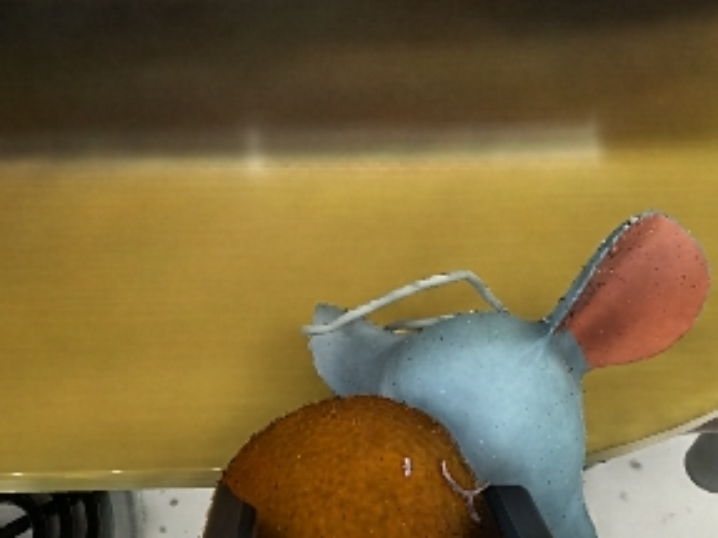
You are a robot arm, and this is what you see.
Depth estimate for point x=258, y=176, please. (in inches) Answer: 8.3 in
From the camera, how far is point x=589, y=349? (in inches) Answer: 5.3 in
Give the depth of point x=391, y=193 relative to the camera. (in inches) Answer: 8.3 in
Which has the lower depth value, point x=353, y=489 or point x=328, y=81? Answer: Point x=353, y=489
